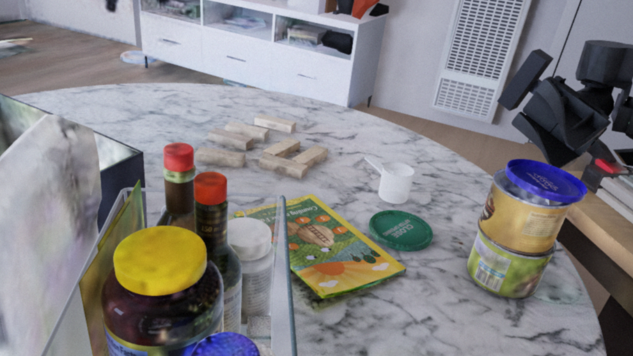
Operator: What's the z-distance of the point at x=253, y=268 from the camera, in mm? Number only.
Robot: 421
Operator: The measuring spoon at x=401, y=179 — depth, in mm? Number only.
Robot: 682
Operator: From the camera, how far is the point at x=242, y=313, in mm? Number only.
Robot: 446
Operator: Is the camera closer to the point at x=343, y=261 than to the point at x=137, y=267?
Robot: No.
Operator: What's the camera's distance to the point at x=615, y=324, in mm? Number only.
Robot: 775
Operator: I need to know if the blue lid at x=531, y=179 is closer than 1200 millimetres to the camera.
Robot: Yes.
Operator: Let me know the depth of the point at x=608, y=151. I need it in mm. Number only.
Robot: 887
